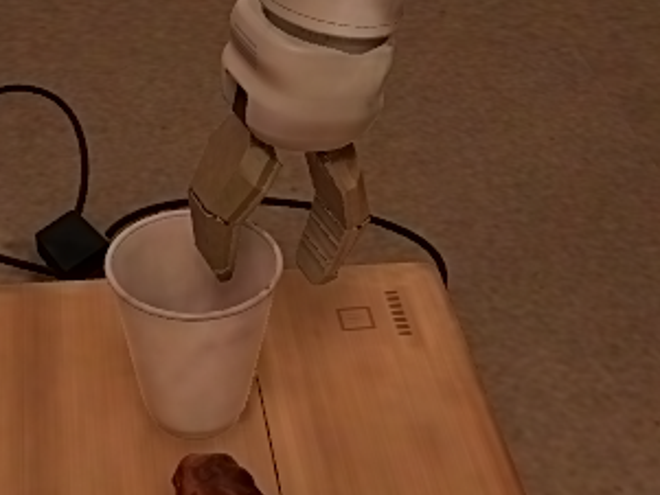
Compared with the surface at (51,412), is the surface at (251,38) farther from the camera? (yes/no) Answer: no
distance from camera to the whitish cup @ (183,347)? Answer: 76 centimetres
Depth estimate for the surface at (610,388), please. Answer: 156 centimetres
I'd like to know which is nearer the camera: the surface at (441,14) or the surface at (382,211). Answer: the surface at (382,211)
The surface at (571,373) — depth? Answer: 158 centimetres
